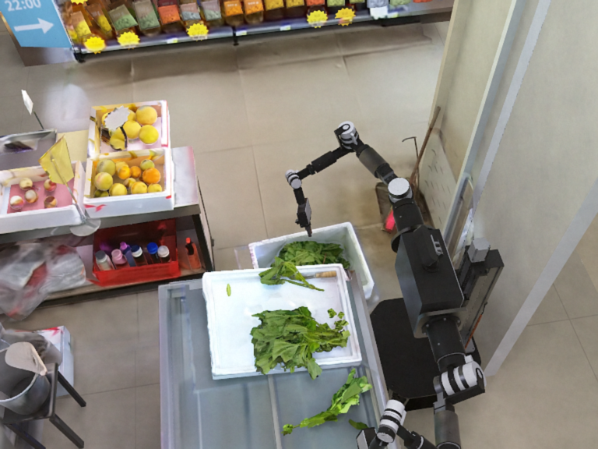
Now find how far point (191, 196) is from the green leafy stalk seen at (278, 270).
Approximately 0.67 meters.
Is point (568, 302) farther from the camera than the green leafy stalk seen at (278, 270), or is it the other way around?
Point (568, 302).
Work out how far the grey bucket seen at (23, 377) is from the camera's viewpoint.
Approximately 2.79 meters.
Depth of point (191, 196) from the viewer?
Approximately 2.97 meters.
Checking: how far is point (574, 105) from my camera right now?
Approximately 1.99 meters.
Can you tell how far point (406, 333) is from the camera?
Approximately 3.07 meters.
